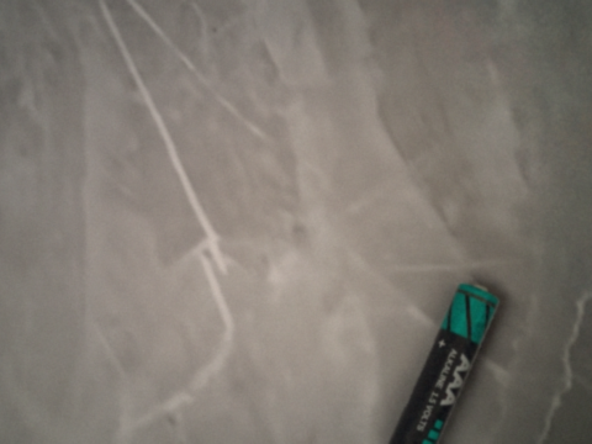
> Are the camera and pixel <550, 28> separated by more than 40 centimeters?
no
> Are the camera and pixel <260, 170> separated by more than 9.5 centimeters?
yes
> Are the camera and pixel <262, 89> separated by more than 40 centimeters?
no
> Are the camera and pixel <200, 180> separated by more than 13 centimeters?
yes
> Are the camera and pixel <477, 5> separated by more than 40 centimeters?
no
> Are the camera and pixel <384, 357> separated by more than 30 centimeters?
no
